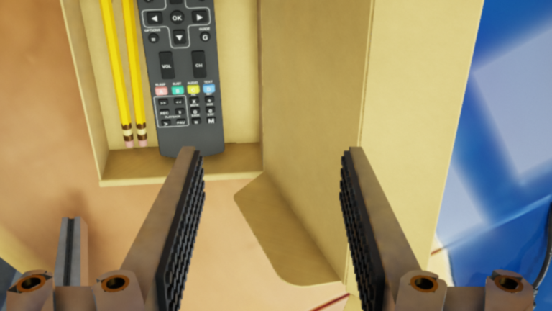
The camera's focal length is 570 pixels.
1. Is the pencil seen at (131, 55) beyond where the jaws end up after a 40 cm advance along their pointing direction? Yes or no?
no
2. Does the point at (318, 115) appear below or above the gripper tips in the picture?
above
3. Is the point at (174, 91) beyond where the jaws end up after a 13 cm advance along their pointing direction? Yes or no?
yes
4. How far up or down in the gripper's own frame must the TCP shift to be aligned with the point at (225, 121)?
down 0.066 m
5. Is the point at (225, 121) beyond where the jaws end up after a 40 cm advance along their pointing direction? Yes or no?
no
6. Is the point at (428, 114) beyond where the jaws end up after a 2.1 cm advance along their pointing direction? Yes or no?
yes
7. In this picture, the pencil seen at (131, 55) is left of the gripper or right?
left
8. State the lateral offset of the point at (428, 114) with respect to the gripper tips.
right 0.065 m
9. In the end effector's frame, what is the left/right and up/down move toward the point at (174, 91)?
left 0.069 m, down 0.032 m
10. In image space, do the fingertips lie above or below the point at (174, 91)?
below
